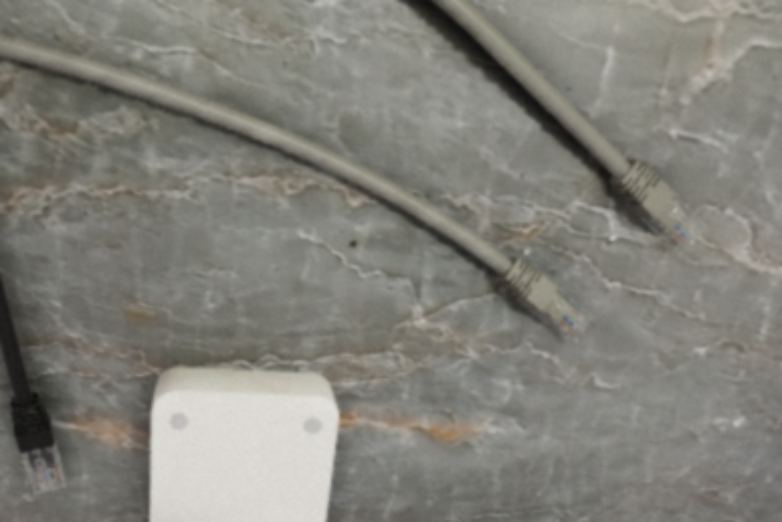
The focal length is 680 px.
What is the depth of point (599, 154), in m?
0.241
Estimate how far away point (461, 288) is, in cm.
26.3
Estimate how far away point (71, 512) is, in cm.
28.3
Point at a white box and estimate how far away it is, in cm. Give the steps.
Position in the image: (225, 518)
Endpoints: (149, 488), (329, 495)
Apparent size = √((329 - 149)² + (495 - 488)²) = 180 px
Actual size ≈ 6.9 cm
Depth = focal length × actual size / apparent size = 680 × 6.9 / 180 = 26.1 cm
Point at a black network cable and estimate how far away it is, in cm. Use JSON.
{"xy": [43, 464], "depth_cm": 25.8}
